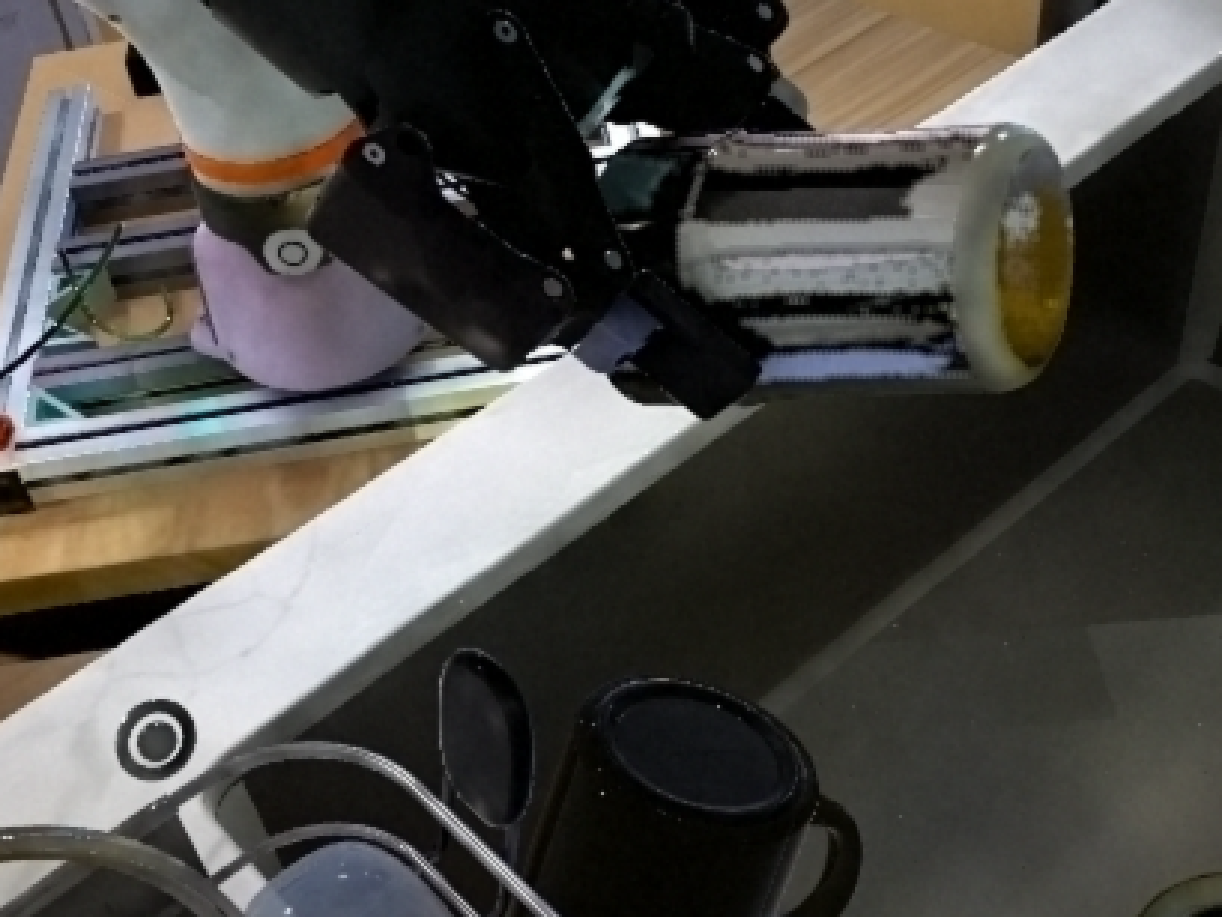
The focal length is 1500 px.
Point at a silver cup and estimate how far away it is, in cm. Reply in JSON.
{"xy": [808, 264], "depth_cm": 32.7}
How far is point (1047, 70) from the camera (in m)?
0.837
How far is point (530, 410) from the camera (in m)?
0.706
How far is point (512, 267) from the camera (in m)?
0.321
